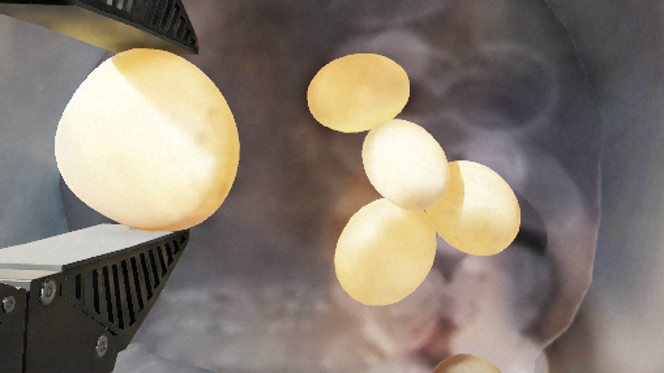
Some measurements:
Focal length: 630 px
To grasp the potato at (165, 166), what opening width is needed? -> 5.2 centimeters
What is the distance between the camera and the small yellow potato at (382, 239)? -> 29.9 centimeters
How far into the scene is the potato at (165, 166), counting from the camera? -> 17.4 centimeters
